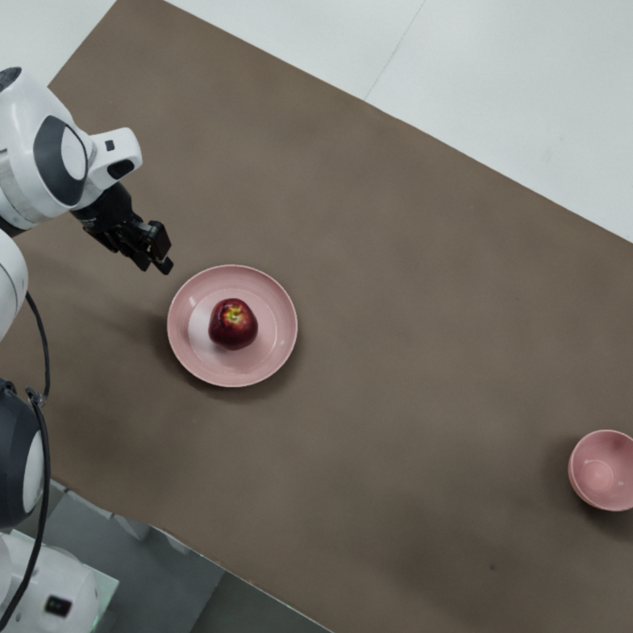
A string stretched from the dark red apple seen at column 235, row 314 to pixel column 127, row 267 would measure 22 cm.
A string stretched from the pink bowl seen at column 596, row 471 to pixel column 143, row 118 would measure 92 cm.
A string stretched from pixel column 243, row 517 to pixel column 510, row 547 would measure 39 cm.
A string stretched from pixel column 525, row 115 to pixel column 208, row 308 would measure 66 cm.
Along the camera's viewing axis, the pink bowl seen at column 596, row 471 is 132 cm out.
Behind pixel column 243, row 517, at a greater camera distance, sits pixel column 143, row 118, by 22 cm.
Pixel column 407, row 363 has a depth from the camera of 136 cm.
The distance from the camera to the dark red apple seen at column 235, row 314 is 126 cm.
